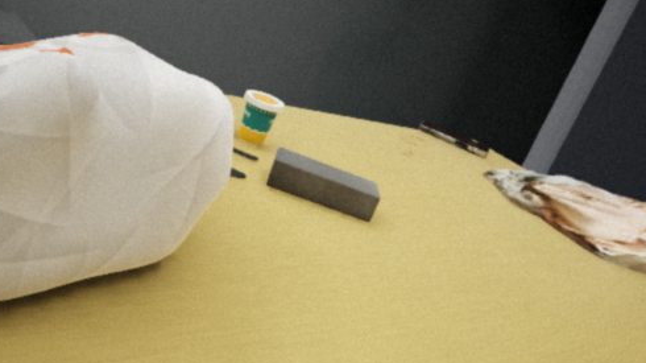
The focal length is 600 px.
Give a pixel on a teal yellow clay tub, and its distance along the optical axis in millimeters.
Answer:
(256, 127), 746 millimeters

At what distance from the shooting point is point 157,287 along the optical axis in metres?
0.400

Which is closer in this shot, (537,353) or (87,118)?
(87,118)

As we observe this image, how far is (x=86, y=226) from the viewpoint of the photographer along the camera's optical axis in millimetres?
319

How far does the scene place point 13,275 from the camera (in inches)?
11.81

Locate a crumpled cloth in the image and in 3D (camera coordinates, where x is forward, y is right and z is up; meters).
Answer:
(510,182), at (1.058, 0.333, -0.002)

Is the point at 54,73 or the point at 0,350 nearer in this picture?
the point at 54,73

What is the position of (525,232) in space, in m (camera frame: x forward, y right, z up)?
(0.841, 0.285, -0.072)

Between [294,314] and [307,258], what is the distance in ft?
0.313

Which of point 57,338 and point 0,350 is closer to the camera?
point 0,350

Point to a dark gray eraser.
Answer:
[298,166]

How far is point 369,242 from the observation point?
0.605m

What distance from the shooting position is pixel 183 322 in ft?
1.233

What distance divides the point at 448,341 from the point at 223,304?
188mm

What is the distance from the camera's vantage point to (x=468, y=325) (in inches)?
20.36

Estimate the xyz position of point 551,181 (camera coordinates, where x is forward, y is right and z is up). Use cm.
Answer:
(110.9, 42.4, 0.0)

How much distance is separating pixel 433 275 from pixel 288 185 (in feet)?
0.583

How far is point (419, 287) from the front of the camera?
0.551 metres

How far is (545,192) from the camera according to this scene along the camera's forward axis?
3.316ft

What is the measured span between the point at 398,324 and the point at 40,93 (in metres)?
0.321
